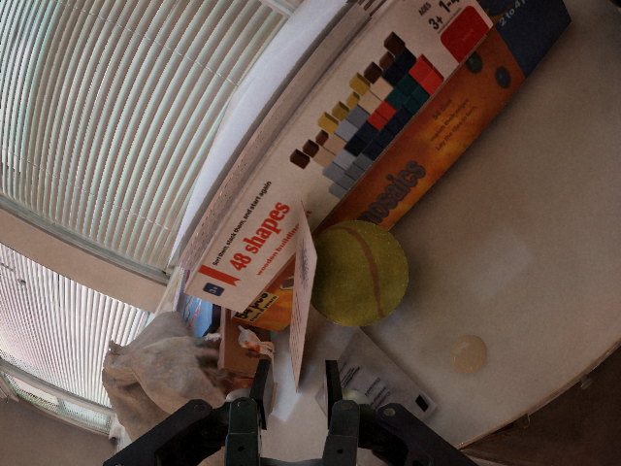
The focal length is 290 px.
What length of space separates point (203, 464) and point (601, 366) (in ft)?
3.83

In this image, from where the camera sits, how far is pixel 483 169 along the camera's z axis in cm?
15.4

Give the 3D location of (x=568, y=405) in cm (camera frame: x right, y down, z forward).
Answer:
(89.2, 59.7, 59.4)

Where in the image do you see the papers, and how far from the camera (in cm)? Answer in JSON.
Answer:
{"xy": [258, 132], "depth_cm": 14.5}

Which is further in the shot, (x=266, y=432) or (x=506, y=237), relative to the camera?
(x=266, y=432)

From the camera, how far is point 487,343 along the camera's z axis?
0.12 m

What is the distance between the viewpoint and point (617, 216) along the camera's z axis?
7.7 cm

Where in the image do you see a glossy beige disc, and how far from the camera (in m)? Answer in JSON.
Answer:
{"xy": [473, 356], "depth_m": 0.111}

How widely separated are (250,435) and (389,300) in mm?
94

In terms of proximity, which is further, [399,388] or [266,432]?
[266,432]

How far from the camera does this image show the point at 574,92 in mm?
106

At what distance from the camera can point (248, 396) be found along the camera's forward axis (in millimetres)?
123

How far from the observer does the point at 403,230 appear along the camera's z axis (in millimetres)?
195

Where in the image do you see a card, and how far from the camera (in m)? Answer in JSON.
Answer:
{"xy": [303, 266], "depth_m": 0.157}

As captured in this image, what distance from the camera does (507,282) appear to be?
0.12m

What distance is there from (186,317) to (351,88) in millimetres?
355

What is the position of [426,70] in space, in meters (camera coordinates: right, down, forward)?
(0.060, -0.084, 0.126)

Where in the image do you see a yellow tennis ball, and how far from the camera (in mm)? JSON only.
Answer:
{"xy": [359, 260], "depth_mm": 141}

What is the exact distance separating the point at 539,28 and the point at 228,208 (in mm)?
236

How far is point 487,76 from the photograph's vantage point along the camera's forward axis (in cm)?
13.6
